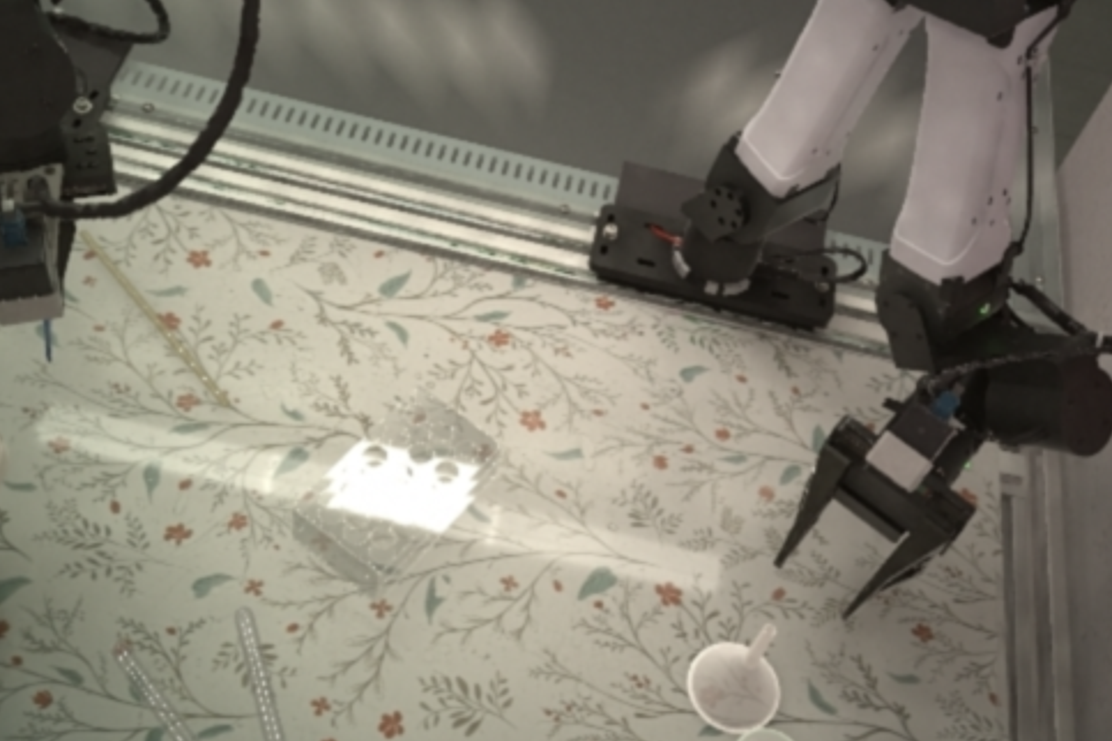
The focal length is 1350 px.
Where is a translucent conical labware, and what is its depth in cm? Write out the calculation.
Position in the image: (721, 686)
Edges: (730, 642), (736, 733)
Size in the image = √((736 - 730)² + (733 - 642)²) = 91 px
Real size ≈ 5.8 cm
Distance = focal length × real size / size in the image = 1350 × 5.8 / 91 = 86.0 cm
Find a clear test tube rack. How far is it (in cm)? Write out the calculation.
Position in the image: (385, 472)
Edges: (327, 563), (465, 415)
Size in the image = √((465 - 327)² + (563 - 415)²) = 202 px
Real size ≈ 13.6 cm
Distance = focal length × real size / size in the image = 1350 × 13.6 / 202 = 90.9 cm
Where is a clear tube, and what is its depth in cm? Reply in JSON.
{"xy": [169, 719], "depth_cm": 80.5}
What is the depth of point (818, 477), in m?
0.860
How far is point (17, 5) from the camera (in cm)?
62.1
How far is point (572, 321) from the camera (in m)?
1.051
